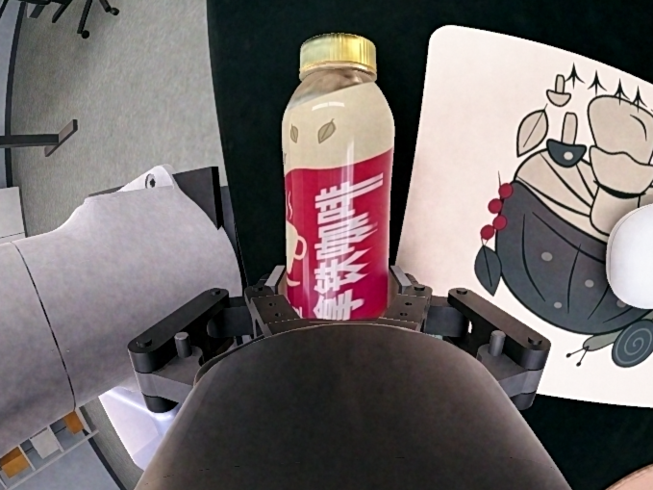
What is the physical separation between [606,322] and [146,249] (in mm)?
291

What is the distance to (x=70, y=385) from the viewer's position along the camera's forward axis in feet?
0.393

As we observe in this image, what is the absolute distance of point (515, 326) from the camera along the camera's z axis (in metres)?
0.096

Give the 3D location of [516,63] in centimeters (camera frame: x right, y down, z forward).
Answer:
(10.5, -10.0, 13.5)

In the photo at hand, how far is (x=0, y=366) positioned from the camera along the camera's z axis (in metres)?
0.081

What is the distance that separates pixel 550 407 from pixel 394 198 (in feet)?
0.604

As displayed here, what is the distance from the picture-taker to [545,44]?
125 mm

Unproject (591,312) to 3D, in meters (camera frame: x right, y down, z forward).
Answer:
(0.160, 0.042, 0.145)

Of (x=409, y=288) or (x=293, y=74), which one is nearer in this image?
(x=409, y=288)

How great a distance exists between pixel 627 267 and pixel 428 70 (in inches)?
6.02

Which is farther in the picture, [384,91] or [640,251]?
[384,91]

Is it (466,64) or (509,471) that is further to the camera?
(466,64)

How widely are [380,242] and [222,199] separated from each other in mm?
134

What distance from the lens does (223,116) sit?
0.212 meters

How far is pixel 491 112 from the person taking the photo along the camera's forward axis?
14.7 cm

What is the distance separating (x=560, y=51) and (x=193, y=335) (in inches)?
8.95

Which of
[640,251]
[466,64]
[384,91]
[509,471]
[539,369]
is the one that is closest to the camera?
[509,471]

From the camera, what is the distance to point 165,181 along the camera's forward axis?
23.3cm

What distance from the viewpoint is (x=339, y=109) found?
0.127m

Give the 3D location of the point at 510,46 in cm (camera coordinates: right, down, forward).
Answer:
(10.2, -11.0, 13.4)

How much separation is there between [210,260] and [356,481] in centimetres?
20.9

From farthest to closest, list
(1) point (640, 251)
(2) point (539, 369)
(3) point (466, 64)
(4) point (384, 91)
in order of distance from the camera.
(4) point (384, 91)
(3) point (466, 64)
(1) point (640, 251)
(2) point (539, 369)

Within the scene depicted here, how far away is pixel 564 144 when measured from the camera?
0.135 metres
